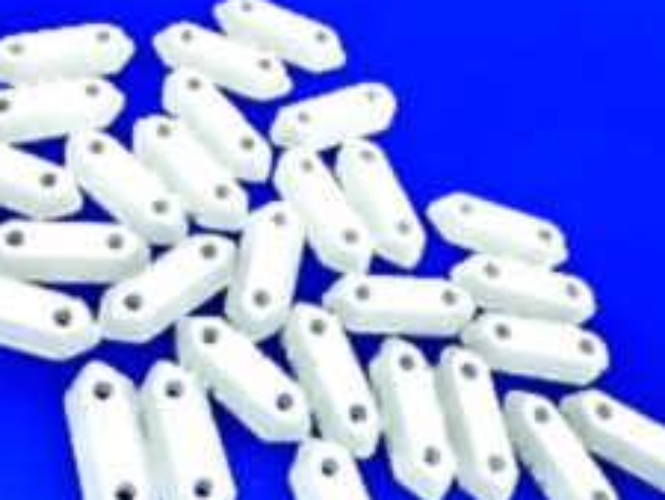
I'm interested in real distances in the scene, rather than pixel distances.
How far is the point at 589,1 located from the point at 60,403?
0.18 metres

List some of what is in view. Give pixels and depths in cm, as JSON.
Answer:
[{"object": "small white plate", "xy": [533, 412], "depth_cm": 20.4}]

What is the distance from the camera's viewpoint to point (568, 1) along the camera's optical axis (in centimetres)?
27.3

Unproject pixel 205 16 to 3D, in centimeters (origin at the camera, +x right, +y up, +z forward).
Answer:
(-3.0, 5.6, 23.8)

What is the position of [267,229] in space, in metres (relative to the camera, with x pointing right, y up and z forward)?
(-0.013, 0.004, 0.208)

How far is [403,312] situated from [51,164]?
3.08 inches

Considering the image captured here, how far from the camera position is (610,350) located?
0.22 metres

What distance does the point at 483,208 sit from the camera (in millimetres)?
225

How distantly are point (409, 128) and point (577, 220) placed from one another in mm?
45

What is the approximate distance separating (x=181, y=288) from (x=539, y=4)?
13.4cm

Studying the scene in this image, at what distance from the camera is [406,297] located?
209 millimetres

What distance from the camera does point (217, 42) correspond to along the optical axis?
228 mm

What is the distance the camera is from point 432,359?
0.692 feet

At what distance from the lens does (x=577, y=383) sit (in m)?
0.21

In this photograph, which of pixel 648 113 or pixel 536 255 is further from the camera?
pixel 648 113

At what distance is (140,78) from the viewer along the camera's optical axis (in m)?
0.23
